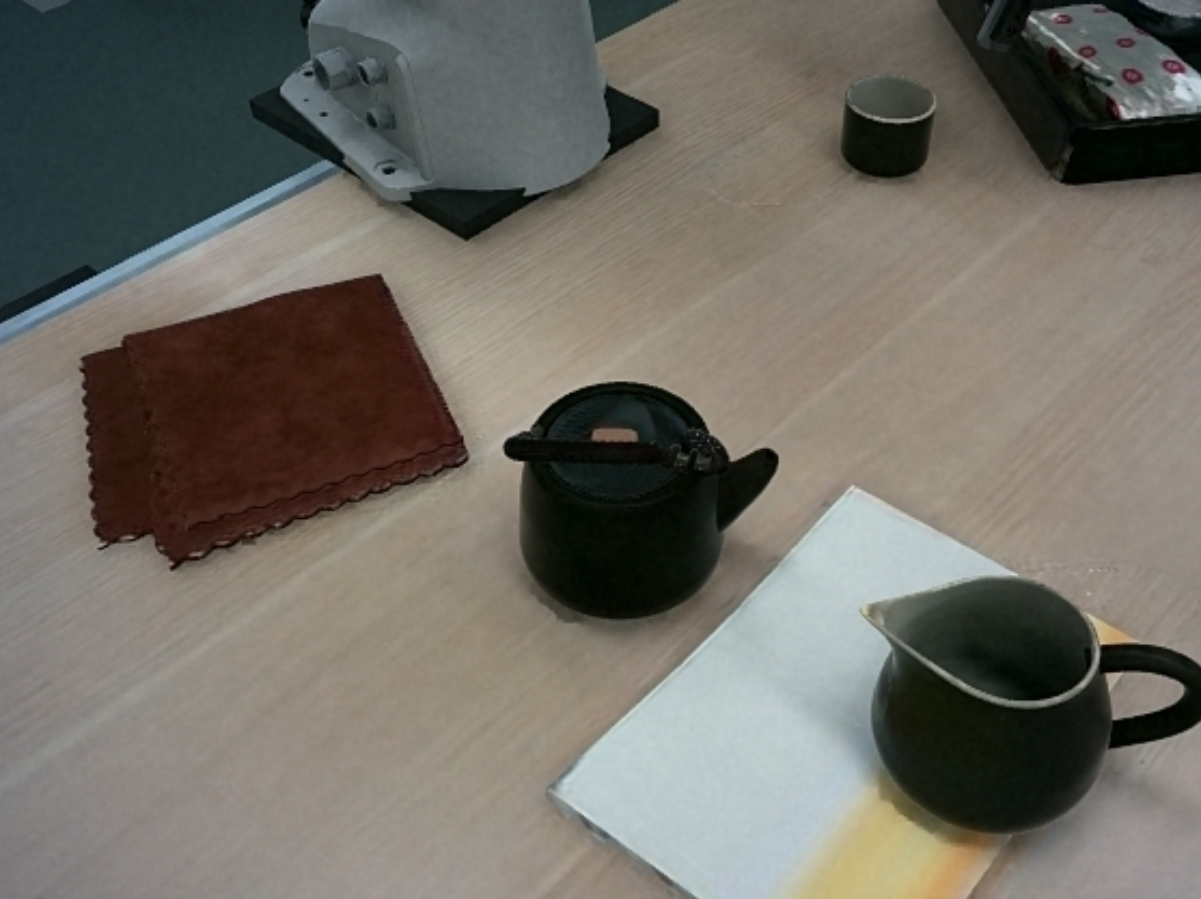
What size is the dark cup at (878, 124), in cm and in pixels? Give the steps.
Physical size ≈ 5.5 cm
Opposite edges: (843, 121), (931, 131)
Size in pixels = √((931 - 843)² + (131 - 121)²) = 89 px
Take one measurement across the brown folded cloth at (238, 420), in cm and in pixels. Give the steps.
Physical size ≈ 16.8 cm
Opposite edges: (88, 475), (422, 353)
Size in pixels = √((422 - 88)² + (475 - 353)²) = 356 px
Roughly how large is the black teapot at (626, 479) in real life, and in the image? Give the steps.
Physical size ≈ 10.4 cm
Opposite edges: (556, 603), (676, 394)
Size in pixels = √((676 - 556)² + (603 - 394)²) = 241 px
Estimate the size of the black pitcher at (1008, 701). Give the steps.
Physical size ≈ 11.7 cm
Opposite edges: (873, 737), (1185, 655)
Size in pixels = √((1185 - 873)² + (737 - 655)²) = 323 px
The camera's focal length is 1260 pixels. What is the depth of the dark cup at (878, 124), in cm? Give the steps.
Depth = focal length × physical size / size in pixels = 1260 × 5.5 / 89 = 77.9 cm
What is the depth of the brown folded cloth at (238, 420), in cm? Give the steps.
Depth = focal length × physical size / size in pixels = 1260 × 16.8 / 356 = 59.5 cm
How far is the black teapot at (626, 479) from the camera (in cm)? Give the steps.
Depth = focal length × physical size / size in pixels = 1260 × 10.4 / 241 = 54.4 cm
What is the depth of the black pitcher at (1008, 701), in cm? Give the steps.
Depth = focal length × physical size / size in pixels = 1260 × 11.7 / 323 = 45.6 cm
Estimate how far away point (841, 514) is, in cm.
59.1
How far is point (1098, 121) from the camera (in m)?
0.766
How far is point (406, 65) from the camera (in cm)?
70.0
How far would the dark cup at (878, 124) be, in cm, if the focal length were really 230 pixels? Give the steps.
Depth = focal length × physical size / size in pixels = 230 × 5.5 / 89 = 14.2 cm
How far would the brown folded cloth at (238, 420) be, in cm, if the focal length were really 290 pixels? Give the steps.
Depth = focal length × physical size / size in pixels = 290 × 16.8 / 356 = 13.7 cm
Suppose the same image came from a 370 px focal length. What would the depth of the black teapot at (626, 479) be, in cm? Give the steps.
Depth = focal length × physical size / size in pixels = 370 × 10.4 / 241 = 16.0 cm
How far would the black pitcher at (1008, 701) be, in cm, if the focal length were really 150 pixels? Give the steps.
Depth = focal length × physical size / size in pixels = 150 × 11.7 / 323 = 5.4 cm
